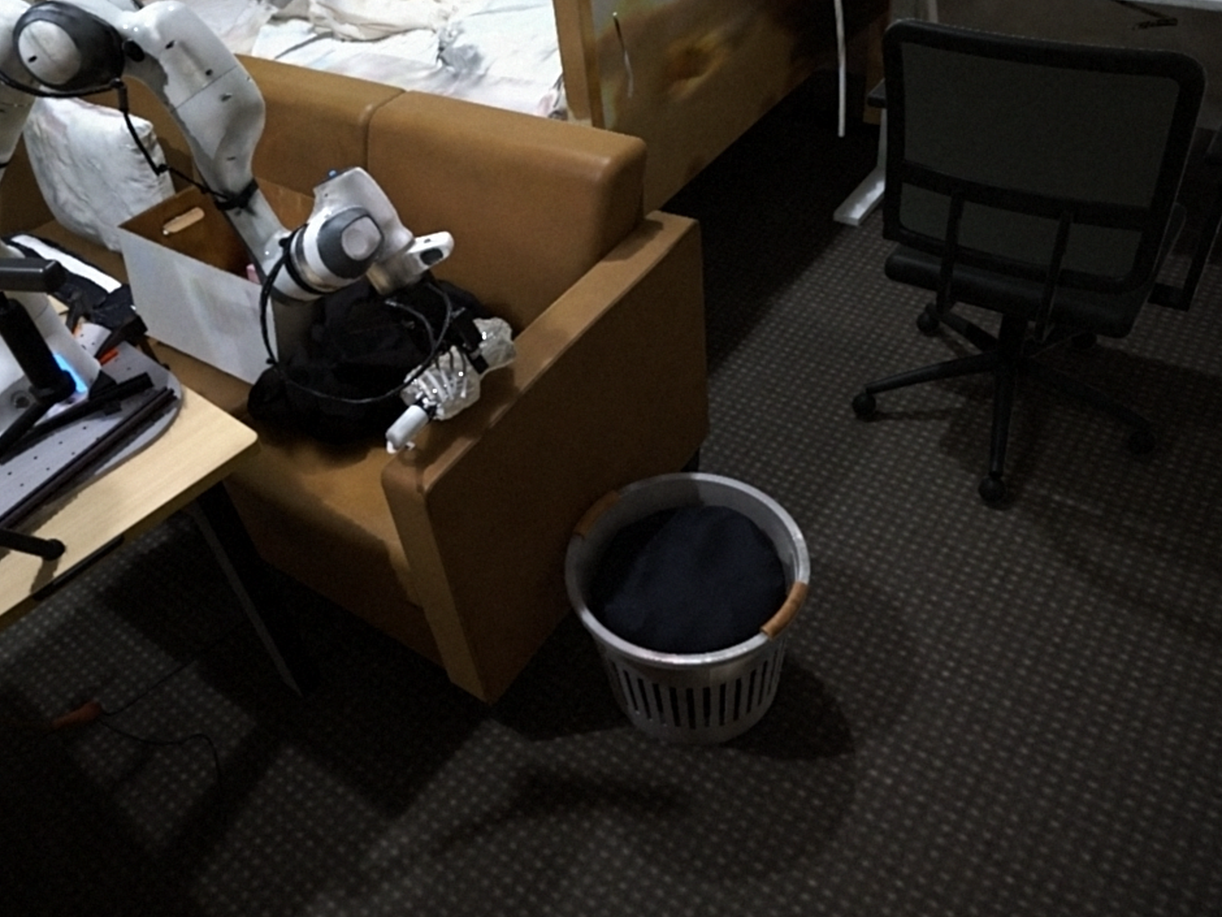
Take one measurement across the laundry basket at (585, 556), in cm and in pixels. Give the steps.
Physical size ≈ 48.2 cm
Edge pixels: (637, 726), (717, 476)
Size in pixels = √((717 − 637)² + (726 − 476)²) = 262 px
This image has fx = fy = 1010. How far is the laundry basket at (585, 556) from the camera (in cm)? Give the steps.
Depth = focal length × physical size / size in pixels = 1010 × 48.2 / 262 = 185.8 cm
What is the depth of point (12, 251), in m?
1.41
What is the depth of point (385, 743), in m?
1.93
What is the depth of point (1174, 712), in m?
1.77
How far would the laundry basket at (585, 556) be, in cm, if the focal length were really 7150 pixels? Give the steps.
Depth = focal length × physical size / size in pixels = 7150 × 48.2 / 262 = 1315.4 cm
